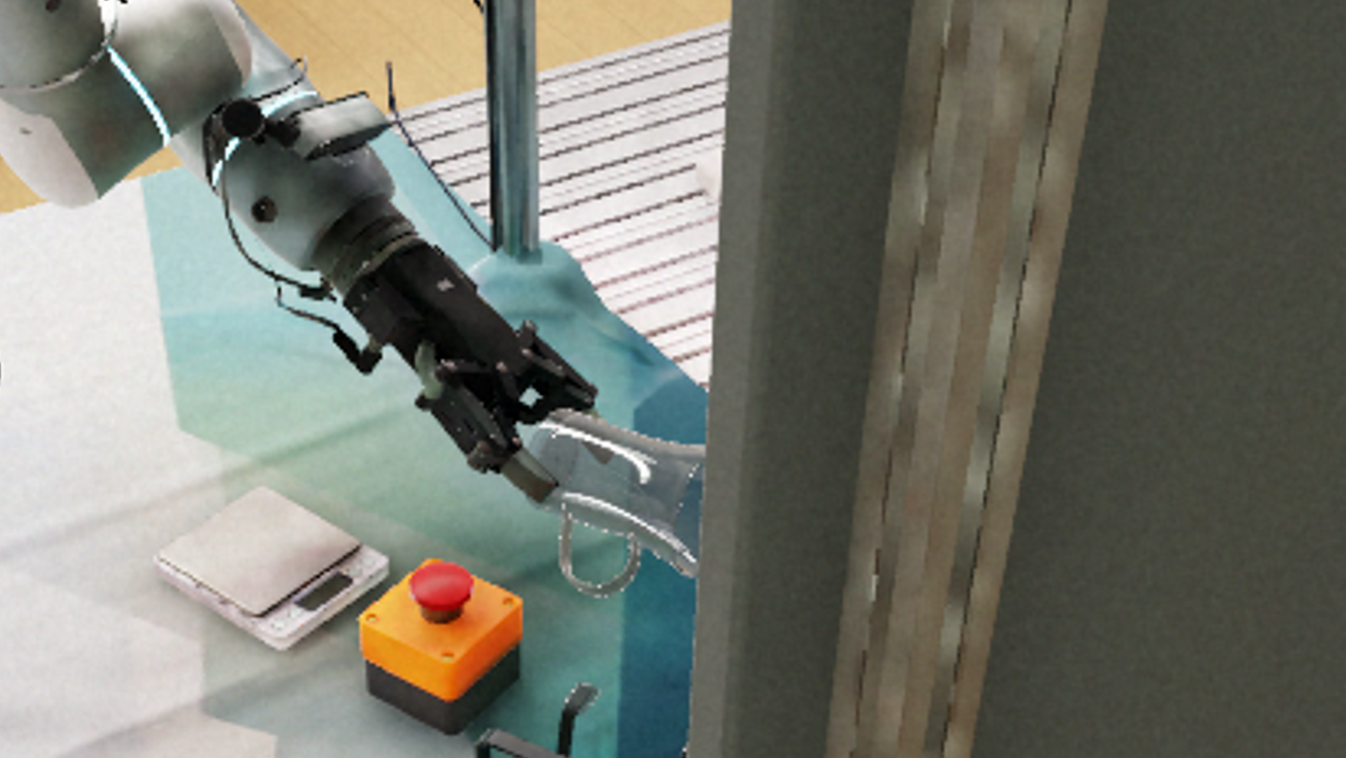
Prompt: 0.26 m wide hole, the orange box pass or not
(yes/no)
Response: yes

